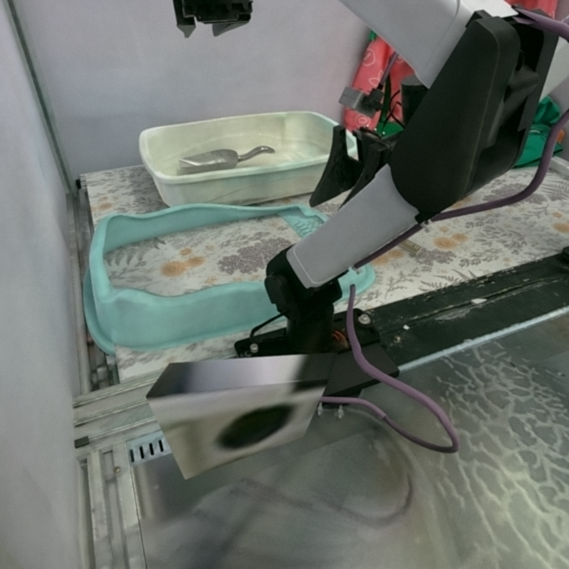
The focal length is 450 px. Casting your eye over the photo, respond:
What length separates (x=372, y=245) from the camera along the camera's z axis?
0.43m

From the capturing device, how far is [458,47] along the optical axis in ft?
0.90

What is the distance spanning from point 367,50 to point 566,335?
2.953ft

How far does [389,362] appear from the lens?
602 mm

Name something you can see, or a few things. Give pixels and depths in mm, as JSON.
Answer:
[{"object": "grey scoop", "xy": [193, 163], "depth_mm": 1110}]

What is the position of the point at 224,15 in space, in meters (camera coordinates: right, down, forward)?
(-0.069, -0.310, 0.518)

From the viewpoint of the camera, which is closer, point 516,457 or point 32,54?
point 516,457

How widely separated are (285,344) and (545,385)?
34.3 cm

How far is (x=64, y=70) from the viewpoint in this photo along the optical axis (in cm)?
100.4

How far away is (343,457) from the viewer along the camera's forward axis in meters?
0.51

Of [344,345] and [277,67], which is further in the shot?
[277,67]

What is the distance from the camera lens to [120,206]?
3.208 ft

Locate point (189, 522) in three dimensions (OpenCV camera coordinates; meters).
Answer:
(-0.095, 0.238, 0.450)

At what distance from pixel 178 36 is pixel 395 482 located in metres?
1.04

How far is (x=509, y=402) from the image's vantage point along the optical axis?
0.56 metres

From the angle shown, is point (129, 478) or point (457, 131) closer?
point (457, 131)

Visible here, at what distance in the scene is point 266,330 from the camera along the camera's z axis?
674 millimetres

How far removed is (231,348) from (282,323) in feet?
0.29
